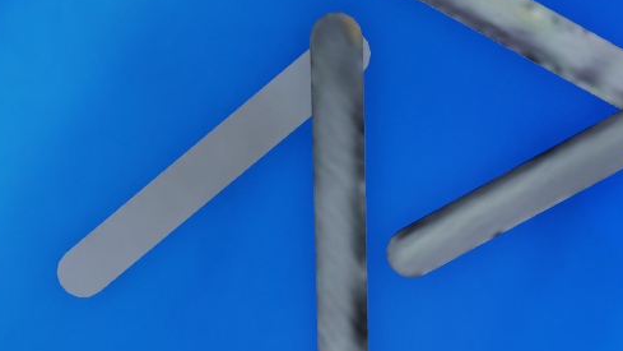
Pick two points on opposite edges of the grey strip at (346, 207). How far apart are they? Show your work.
Real span ≈ 1.3 cm
Opposite edges: (314, 208), (365, 207)
Span in the image = √((365 − 314)² + (208 − 207)²) = 51 px
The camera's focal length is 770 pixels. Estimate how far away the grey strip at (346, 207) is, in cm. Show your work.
Distance from the camera = focal length × real span ÷ span in the image = 770 × 1.3 ÷ 51 = 19.6 cm
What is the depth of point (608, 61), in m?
0.190
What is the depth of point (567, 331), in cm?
20.1
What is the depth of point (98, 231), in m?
0.197
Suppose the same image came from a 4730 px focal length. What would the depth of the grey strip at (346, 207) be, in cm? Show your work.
Distance from the camera = focal length × real span ÷ span in the image = 4730 × 1.3 ÷ 51 = 120.6 cm
